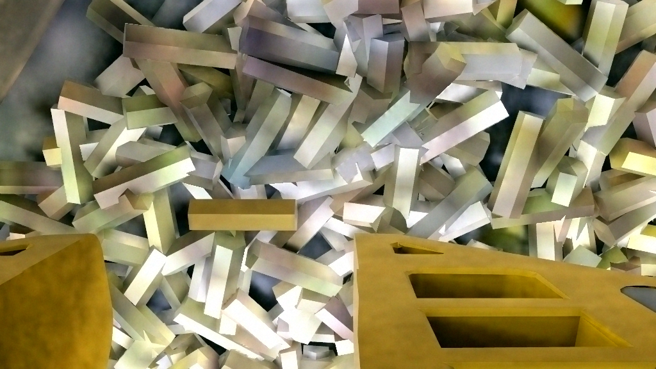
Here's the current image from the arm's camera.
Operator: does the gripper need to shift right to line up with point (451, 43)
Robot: yep
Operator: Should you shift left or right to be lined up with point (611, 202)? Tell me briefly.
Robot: Right, I think.
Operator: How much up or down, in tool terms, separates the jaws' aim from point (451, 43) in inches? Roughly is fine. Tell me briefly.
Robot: A correction of 1 inch up.
